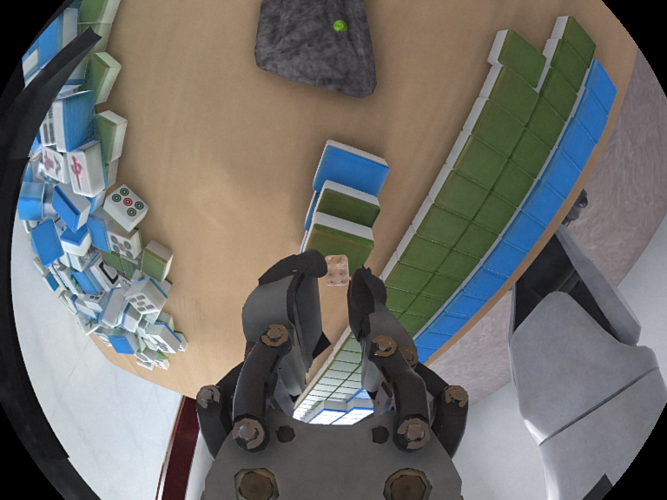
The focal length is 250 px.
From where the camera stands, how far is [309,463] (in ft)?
0.16

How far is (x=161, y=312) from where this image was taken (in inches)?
11.16

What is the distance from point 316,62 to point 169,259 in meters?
0.22

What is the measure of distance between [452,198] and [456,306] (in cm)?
12.3

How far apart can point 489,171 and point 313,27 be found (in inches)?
5.78

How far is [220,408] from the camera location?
0.07m

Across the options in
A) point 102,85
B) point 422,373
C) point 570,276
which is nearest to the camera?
point 422,373

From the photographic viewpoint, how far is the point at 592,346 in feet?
0.56

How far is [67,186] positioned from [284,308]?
0.25m

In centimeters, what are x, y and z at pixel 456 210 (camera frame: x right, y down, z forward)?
(9.1, -2.9, 17.0)

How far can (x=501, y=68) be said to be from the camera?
0.11 m

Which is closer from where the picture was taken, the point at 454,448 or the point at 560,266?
the point at 454,448

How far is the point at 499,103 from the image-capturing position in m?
0.12

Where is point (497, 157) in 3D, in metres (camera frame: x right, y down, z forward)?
(0.114, -0.065, 0.143)

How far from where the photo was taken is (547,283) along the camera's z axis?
0.51 meters

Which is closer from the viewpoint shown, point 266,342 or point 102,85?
point 266,342

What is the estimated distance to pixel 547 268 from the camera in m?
0.50
